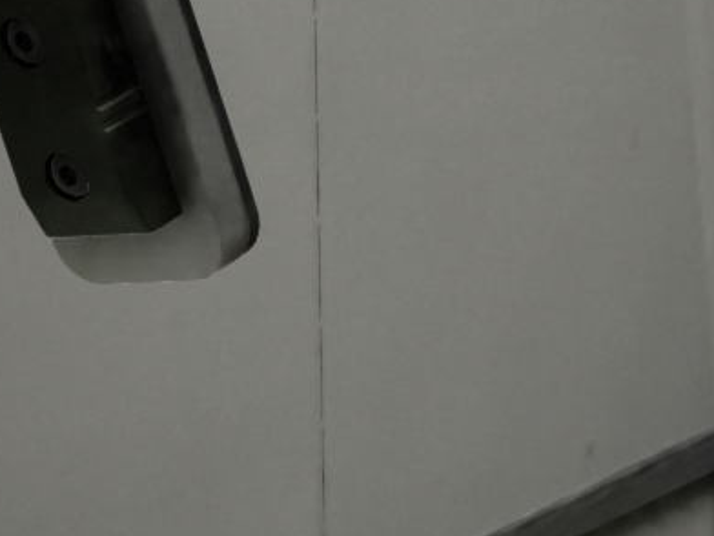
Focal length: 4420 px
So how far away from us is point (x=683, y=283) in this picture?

200 cm.

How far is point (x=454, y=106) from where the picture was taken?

184 cm.

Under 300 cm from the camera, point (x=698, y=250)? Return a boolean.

True

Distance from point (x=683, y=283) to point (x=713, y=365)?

5 cm.

